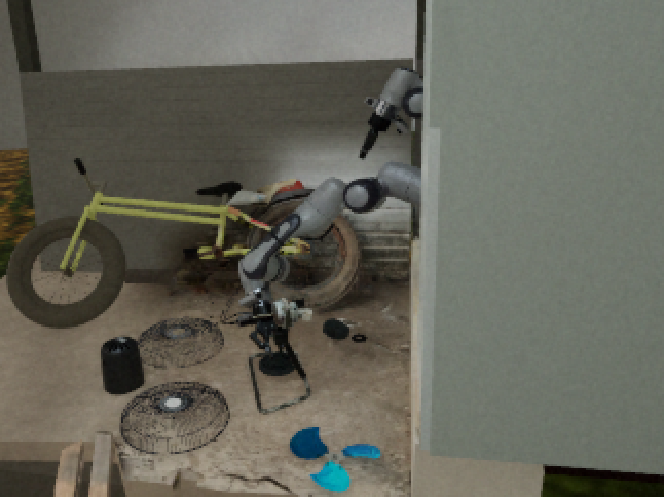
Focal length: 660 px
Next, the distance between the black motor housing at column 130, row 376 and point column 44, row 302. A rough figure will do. 2 ft.
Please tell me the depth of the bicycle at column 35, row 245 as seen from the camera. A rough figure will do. 8 ft.
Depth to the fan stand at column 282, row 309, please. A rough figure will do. 6 ft.
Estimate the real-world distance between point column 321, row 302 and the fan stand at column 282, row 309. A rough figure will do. 2 ft.
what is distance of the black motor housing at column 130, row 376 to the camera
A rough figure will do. 7 ft.
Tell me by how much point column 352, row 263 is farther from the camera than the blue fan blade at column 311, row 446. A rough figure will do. 3 ft.
